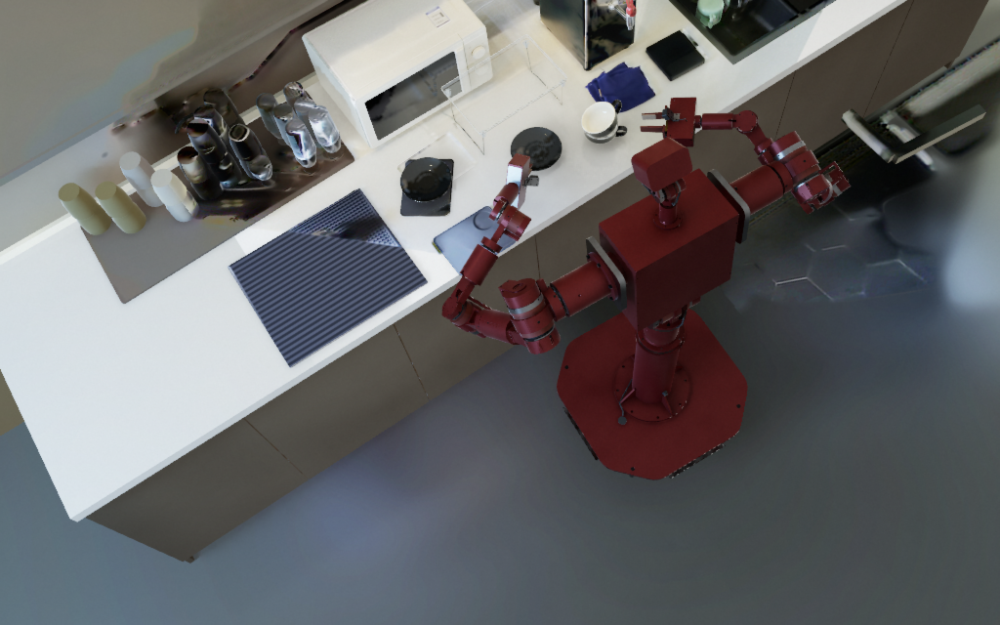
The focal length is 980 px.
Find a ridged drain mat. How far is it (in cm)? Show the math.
Pixel: (286, 286)
Edges: (258, 317), (393, 234)
Apparent size = sqrt((393 - 258)**2 + (317 - 234)**2) = 158 px
True size ~ 44.9 cm
Depth = focal length * true size / apparent size = 980 * 44.9 / 158 = 278.5 cm
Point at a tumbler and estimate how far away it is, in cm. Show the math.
Pixel: (320, 117)
Edges: (313, 107), (332, 144)
Apparent size = sqrt((332 - 313)**2 + (144 - 107)**2) = 42 px
True size ~ 12.7 cm
Depth = focal length * true size / apparent size = 980 * 12.7 / 42 = 296.3 cm
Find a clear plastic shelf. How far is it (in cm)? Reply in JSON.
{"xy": [526, 72], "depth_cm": 287.7}
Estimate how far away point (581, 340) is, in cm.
336.6
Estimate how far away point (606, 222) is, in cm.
232.0
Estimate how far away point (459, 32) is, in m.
2.805
